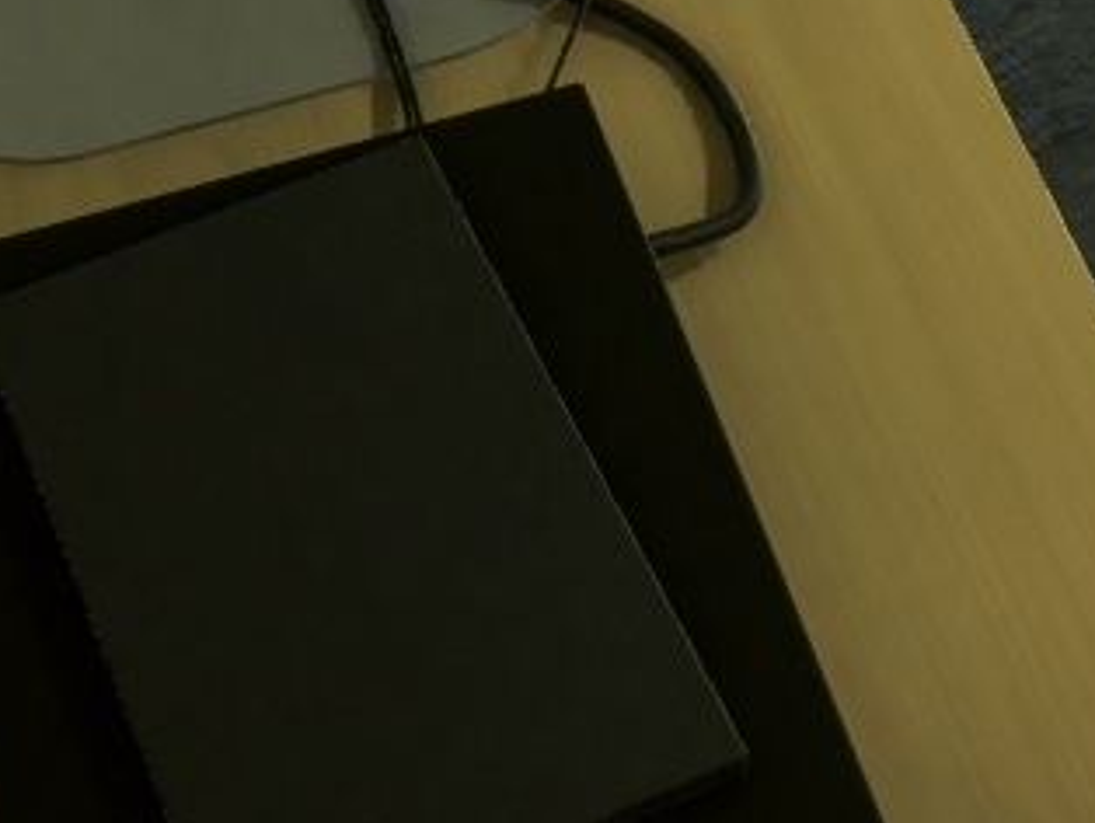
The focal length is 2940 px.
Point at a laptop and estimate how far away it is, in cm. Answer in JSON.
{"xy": [444, 563], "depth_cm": 126.3}
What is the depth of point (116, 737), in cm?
125.2
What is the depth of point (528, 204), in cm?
139.6
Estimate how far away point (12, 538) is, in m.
1.313
